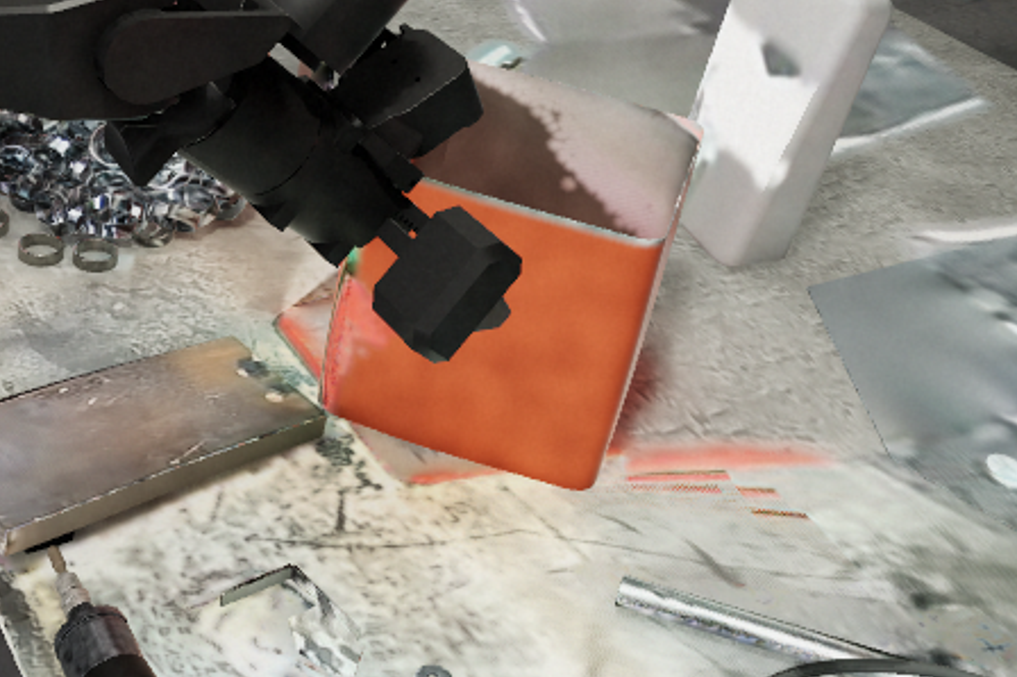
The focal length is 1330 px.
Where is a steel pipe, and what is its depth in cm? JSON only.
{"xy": [772, 637], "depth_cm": 90.0}
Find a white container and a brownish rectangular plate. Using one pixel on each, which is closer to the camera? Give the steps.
White container: pixel (802, 14), depth: about 128.8 cm
Brownish rectangular plate: pixel (130, 423), depth: about 93.3 cm
Compare the depths: 93.3 < 128.8
Answer: brownish rectangular plate
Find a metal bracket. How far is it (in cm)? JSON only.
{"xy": [341, 646], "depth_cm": 83.2}
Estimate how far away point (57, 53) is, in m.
0.478
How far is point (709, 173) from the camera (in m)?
1.398
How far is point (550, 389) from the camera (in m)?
0.983
